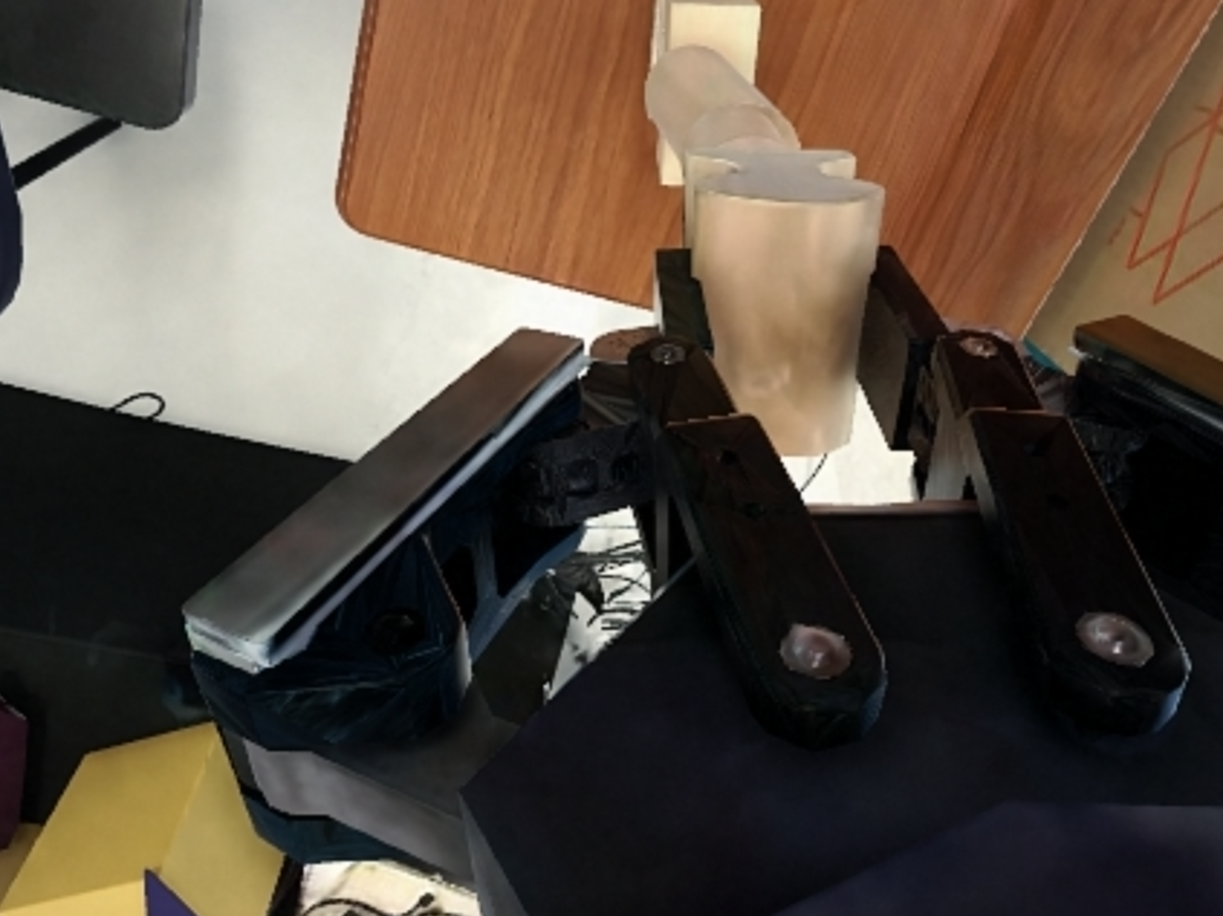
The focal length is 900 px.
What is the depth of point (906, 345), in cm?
13.6
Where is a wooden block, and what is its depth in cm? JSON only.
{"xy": [683, 15], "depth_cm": 28.7}
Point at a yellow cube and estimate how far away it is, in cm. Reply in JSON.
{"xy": [163, 868], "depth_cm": 91.5}
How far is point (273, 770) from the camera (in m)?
0.081
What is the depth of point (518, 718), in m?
1.254
